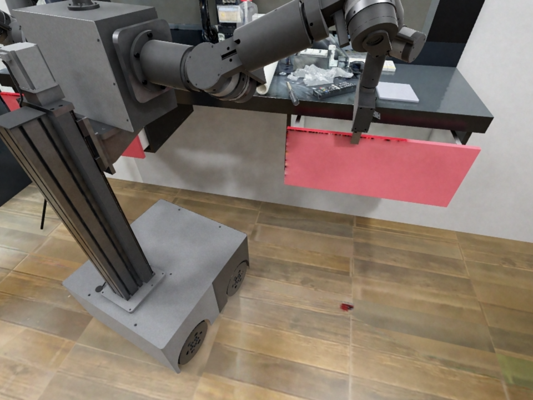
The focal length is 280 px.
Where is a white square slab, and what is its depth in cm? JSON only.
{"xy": [405, 89], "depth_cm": 98.6}
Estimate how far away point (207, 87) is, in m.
0.54
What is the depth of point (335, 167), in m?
1.00
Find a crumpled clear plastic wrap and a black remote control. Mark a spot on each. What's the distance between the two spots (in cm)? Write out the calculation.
Crumpled clear plastic wrap: at (315, 79), depth ≈ 99.7 cm
Black remote control: at (337, 89), depth ≈ 96.0 cm
Gap in the image plane ≈ 8.3 cm
Depth gap = 99.7 - 96.0 = 3.7 cm
Straight-line distance = sqrt(gap in the image plane^2 + depth gap^2) = sqrt(8.3^2 + 3.7^2) = 9.1 cm
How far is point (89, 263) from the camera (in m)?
1.22
